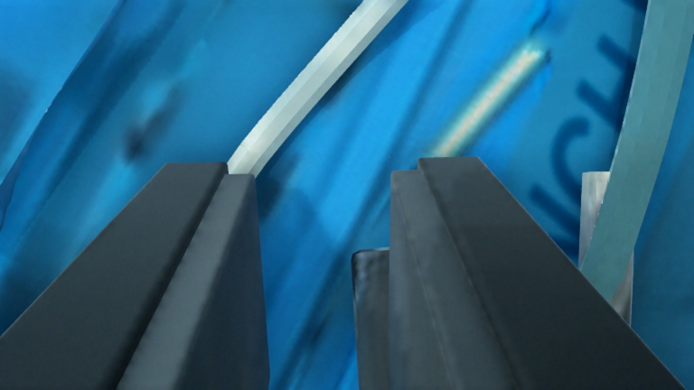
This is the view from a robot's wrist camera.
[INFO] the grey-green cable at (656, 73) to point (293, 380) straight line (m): 0.056
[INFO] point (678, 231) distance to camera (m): 0.074
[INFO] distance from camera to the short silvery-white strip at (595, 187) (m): 0.070
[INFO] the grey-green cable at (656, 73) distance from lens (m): 0.063
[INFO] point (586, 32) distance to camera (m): 0.075
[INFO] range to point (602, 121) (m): 0.075
